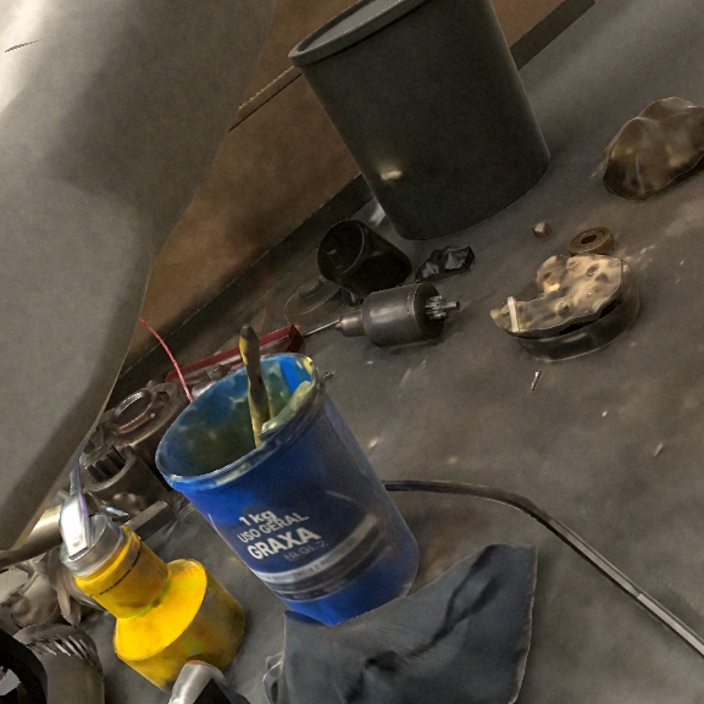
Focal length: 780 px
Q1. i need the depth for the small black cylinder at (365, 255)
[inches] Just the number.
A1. 32.4

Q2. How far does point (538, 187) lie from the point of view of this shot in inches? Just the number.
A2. 35.5

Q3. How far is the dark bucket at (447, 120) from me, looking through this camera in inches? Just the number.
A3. 33.2

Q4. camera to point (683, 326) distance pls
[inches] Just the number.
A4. 22.6

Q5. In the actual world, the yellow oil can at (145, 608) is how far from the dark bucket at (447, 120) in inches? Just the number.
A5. 23.0

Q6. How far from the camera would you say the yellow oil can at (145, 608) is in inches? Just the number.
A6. 19.9

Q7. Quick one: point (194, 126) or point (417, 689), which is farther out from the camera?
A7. point (417, 689)

